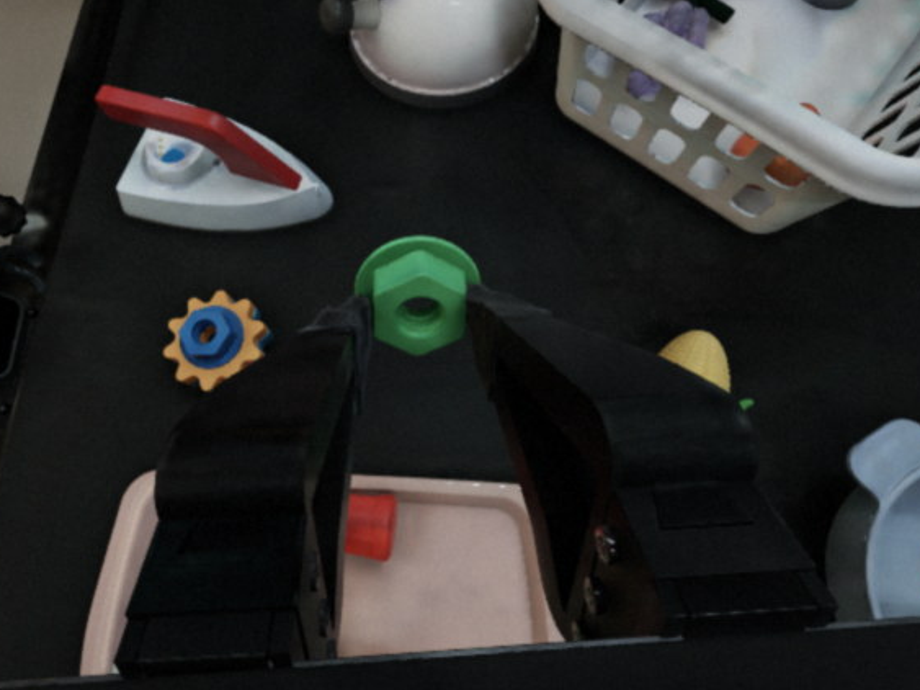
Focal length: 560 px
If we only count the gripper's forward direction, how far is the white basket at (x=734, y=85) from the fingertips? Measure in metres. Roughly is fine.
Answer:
Around 0.10 metres forward.
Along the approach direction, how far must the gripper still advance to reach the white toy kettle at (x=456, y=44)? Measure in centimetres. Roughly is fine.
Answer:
Roughly 22 centimetres ahead of the tips.
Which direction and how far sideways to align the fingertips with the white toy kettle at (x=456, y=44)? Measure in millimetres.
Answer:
It's 39 millimetres right.
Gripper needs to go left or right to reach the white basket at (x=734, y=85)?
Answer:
My answer: right.
